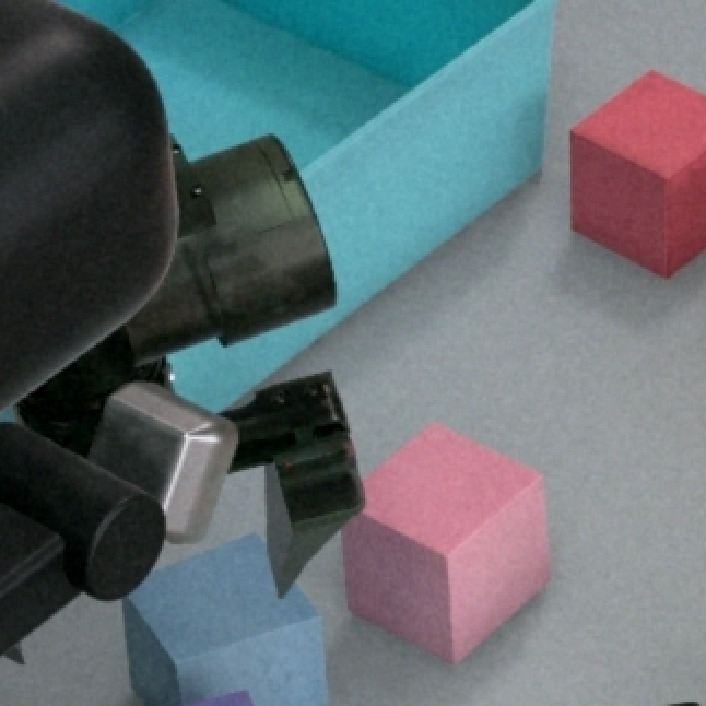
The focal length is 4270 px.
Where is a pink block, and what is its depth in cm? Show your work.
Location: (431, 562)
Opposite edges: (402, 637), (495, 452)
Size in the image = √((495 − 402)² + (637 − 452)²) = 207 px
Real size ≈ 8.5 cm
Distance from the camera = focal length × real size ÷ size in the image = 4270 × 8.5 ÷ 207 = 175.3 cm
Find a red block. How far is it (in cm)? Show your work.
Location: (628, 199)
Opposite edges: (615, 253), (697, 91)
Size in the image = √((697 − 615)² + (253 − 91)²) = 182 px
Real size ≈ 8.2 cm
Distance from the camera = focal length × real size ÷ size in the image = 4270 × 8.2 ÷ 182 = 192.4 cm
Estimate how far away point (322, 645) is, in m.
1.694
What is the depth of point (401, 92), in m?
2.040
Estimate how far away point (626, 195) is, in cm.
192.0
